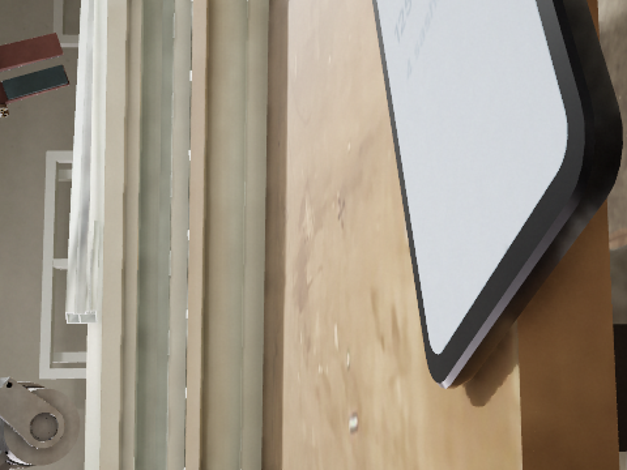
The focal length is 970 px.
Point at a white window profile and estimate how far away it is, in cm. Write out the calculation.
Location: (141, 213)
Edges: (103, 234), (188, 235)
Size in pixels = sqrt((188 - 103)^2 + (235 - 234)^2) = 85 px
Actual size: about 4.1 cm
Depth = focal length * actual size / size in pixels = 970 * 4.1 / 85 = 46.8 cm
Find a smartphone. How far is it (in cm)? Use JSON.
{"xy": [516, 169], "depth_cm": 15.2}
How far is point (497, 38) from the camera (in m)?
0.16
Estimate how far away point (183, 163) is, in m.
0.48
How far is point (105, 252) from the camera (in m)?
0.47
